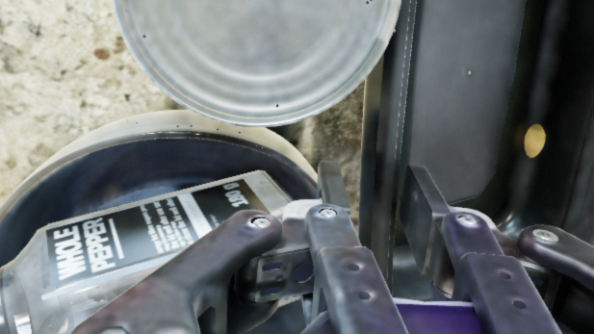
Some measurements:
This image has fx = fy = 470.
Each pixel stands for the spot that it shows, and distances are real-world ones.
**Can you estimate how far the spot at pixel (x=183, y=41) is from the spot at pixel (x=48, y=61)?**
141mm.

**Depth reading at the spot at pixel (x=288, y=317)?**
298mm.

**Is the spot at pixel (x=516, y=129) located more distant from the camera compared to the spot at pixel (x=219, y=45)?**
Yes.

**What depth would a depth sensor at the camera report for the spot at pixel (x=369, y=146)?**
196mm.

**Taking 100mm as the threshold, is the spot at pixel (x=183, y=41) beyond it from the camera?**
Yes.

